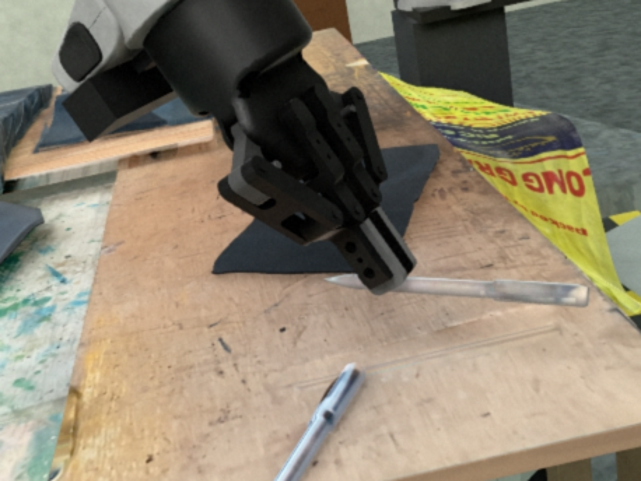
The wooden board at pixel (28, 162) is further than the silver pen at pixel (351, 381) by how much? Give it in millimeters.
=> approx. 464 mm
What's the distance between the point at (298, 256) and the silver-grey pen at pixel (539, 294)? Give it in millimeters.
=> approx. 220 mm
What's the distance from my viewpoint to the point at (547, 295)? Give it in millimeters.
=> approx. 420 mm
